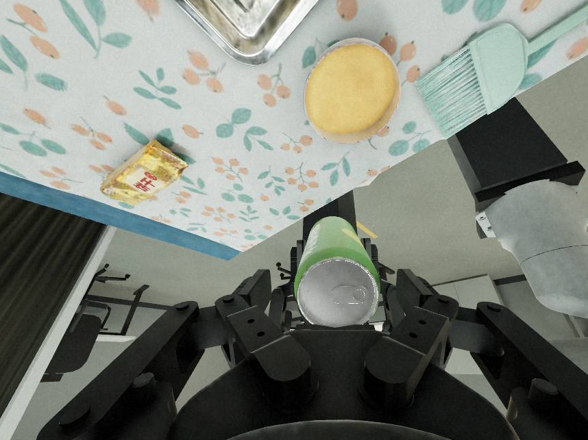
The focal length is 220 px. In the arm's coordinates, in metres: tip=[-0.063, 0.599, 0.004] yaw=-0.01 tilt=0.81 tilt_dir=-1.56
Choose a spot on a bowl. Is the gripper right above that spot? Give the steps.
Bowl: at (359, 92)
Going straight down, the gripper lands at: (331, 234)
Error right in the image ≈ 0.042 m
Error up in the image ≈ -0.001 m
Image right, in the arm's axes = (cos(yaw), sin(yaw)) = (cos(-0.01), sin(-0.01)) = (1.000, -0.010)
Image up, in the arm's axes = (-sin(yaw), cos(yaw)) = (0.010, 1.000)
Move = error right · image right + error up · image up = 0.042 · (1.000, -0.010) + (-0.001) · (0.010, 1.000) = (0.042, -0.001) m
Target = tip + move = (-0.063, 0.599) + (0.042, -0.001) = (-0.021, 0.598) m
Length of the move = √(0.042² + (-0.001)²) = 0.042 m
Lined up (within 0.02 m)? 0.042 ≥ 0.02, so no
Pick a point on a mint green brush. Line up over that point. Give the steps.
Mint green brush: at (448, 99)
Going straight down, the gripper lands at: (331, 234)
Error right in the image ≈ 0.174 m
Error up in the image ≈ -0.030 m (measured in the arm's xy plane; from this camera angle, the point appears above the landing spot)
Image right, in the arm's axes = (cos(yaw), sin(yaw)) = (cos(-0.01), sin(-0.01)) = (1.000, -0.010)
Image up, in the arm's axes = (-sin(yaw), cos(yaw)) = (0.010, 1.000)
Move = error right · image right + error up · image up = 0.174 · (1.000, -0.010) + (-0.030) · (0.010, 1.000) = (0.174, -0.032) m
Target = tip + move = (-0.063, 0.599) + (0.174, -0.032) = (0.111, 0.567) m
Length of the move = √(0.174² + (-0.032)²) = 0.177 m
Lined up before the move (within 0.02 m)? 0.177 ≥ 0.02, so no
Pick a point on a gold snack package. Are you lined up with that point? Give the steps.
Gold snack package: at (153, 174)
Going straight down, the gripper lands at: (331, 234)
Error right in the image ≈ -0.300 m
Error up in the image ≈ -0.117 m (measured in the arm's xy plane; from this camera angle, the point appears above the landing spot)
Image right, in the arm's axes = (cos(yaw), sin(yaw)) = (cos(-0.01), sin(-0.01)) = (1.000, -0.010)
Image up, in the arm's axes = (-sin(yaw), cos(yaw)) = (0.010, 1.000)
Move = error right · image right + error up · image up = -0.300 · (1.000, -0.010) + (-0.117) · (0.010, 1.000) = (-0.301, -0.114) m
Target = tip + move = (-0.063, 0.599) + (-0.301, -0.114) = (-0.364, 0.485) m
Length of the move = √((-0.301)² + (-0.114)²) = 0.322 m
Lined up (within 0.02 m)? 0.322 ≥ 0.02, so no
